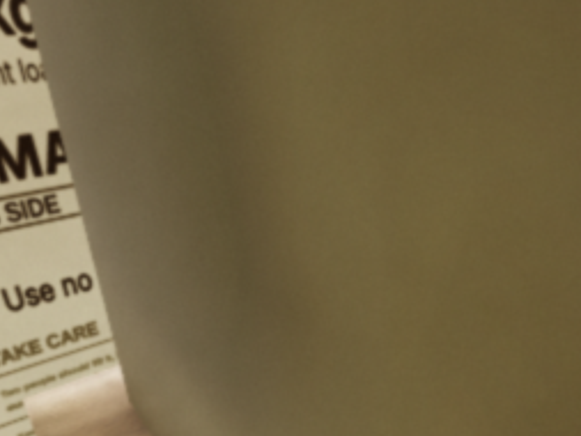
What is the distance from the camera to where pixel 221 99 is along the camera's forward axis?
12.0 cm

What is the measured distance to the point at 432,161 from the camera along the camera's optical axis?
0.07 meters

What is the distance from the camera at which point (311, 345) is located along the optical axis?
0.366ft

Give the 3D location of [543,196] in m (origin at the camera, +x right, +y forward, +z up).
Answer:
(0.028, 0.059, 0.002)

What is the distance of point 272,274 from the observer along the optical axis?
0.12m

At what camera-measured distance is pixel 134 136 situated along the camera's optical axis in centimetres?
17.6

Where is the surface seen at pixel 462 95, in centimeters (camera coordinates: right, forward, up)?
(2.1, 6.6, 1.3)

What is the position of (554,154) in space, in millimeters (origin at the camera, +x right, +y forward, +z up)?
(28, 57, 6)

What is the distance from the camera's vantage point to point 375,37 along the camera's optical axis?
0.251 ft

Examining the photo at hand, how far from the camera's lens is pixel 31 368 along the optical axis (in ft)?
2.13

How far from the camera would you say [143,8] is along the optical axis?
14.3cm

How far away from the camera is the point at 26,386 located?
0.65 meters
